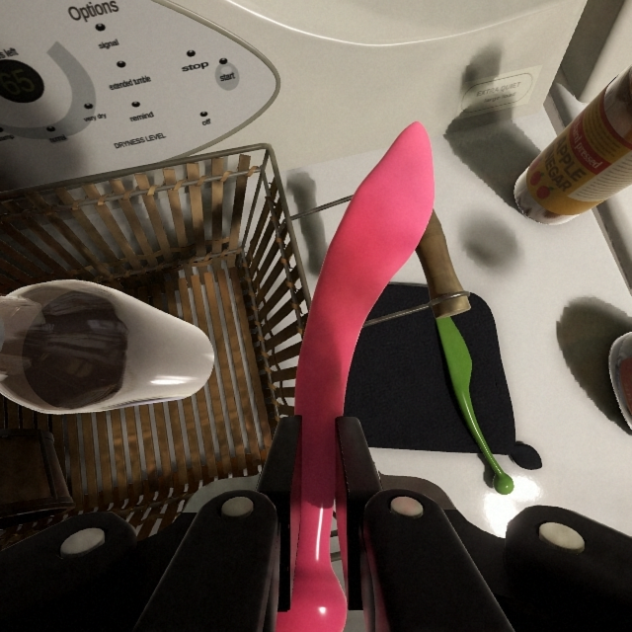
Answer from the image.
Q1. Tell me the distance from the camera to the basket near x=253, y=457. Measure in centimetres.
A1. 26

Q2. Tell me the distance from the camera to the bottle near x=66, y=324. Measure in centimetres.
A2. 13

Q3. Give the lateral move that would center the gripper on the bottle near x=66, y=324. Measure in centimetres.
A3. left 10

Q4. Operator check: the basket near x=253, y=457 left or right of TCP?
A4. left

